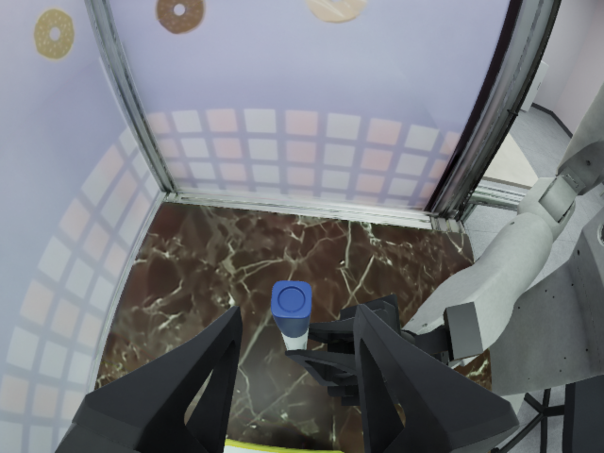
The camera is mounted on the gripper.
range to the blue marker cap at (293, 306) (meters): 0.100
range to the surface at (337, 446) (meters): 0.294
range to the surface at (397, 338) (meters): 0.073
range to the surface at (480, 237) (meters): 1.407
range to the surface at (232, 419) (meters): 0.316
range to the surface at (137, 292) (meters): 0.430
